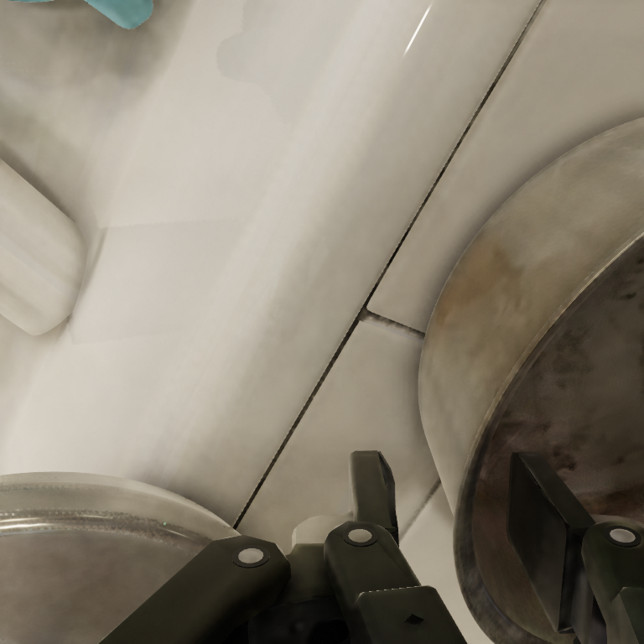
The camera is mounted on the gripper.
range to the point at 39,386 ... 32.6 centimeters
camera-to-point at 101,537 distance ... 18.1 centimeters
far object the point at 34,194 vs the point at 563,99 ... The point at 34,194
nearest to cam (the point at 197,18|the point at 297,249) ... The point at 297,249
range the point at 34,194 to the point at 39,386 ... 8.5 centimeters
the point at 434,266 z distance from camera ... 19.4 centimeters
